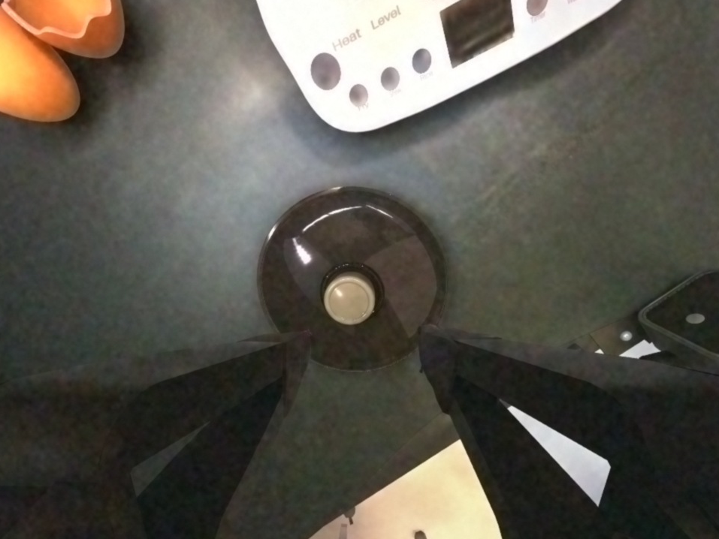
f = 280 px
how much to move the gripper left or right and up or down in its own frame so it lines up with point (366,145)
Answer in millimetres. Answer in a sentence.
The alignment correction needed for point (366,145) in the tool frame is 1mm right and 77mm up.
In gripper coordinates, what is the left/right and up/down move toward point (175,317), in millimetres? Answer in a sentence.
To center point (175,317) on the tool axis, the gripper moves 125mm left and 26mm down.
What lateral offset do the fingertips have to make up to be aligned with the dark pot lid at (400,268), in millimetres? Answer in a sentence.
The lateral shift required before the jaws line up with the dark pot lid at (400,268) is 19mm right.
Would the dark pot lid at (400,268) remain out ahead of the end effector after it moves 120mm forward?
no
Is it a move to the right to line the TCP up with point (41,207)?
no
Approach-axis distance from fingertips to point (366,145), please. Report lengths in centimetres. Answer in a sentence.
The fingertips would come level with point (366,145) after a forward move of 7.0cm.
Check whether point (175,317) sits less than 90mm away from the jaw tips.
no
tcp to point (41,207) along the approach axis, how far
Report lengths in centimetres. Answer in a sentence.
The approach depth from the fingertips to point (41,207) is about 8.1cm.
